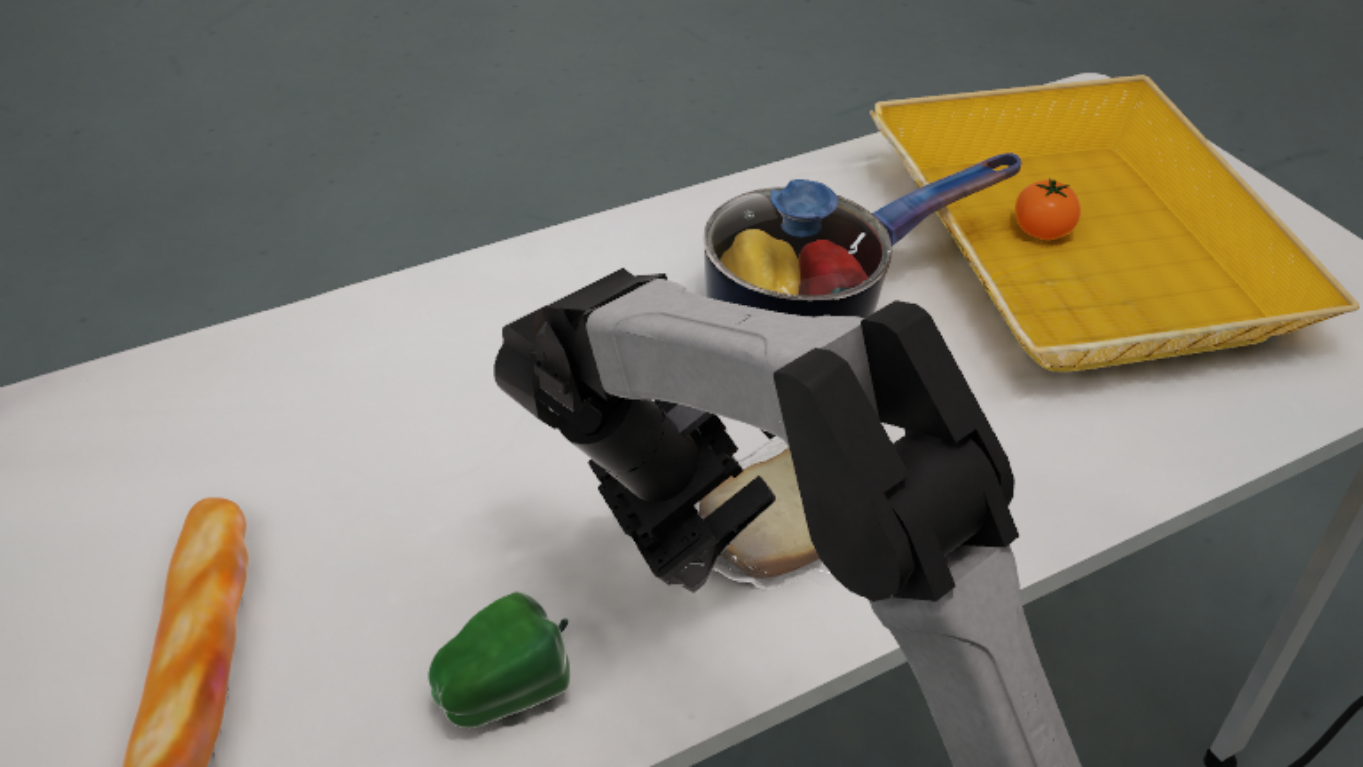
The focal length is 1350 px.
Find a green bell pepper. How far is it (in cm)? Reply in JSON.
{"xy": [524, 673], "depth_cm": 90.8}
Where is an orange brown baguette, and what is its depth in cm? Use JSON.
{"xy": [213, 537], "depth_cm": 101.9}
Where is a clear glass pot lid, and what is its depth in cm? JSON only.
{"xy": [794, 229], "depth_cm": 120.9}
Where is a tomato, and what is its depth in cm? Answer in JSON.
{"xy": [1053, 205], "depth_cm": 135.0}
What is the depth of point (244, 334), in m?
1.244
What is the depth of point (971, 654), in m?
0.674
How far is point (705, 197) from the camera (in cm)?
144.0
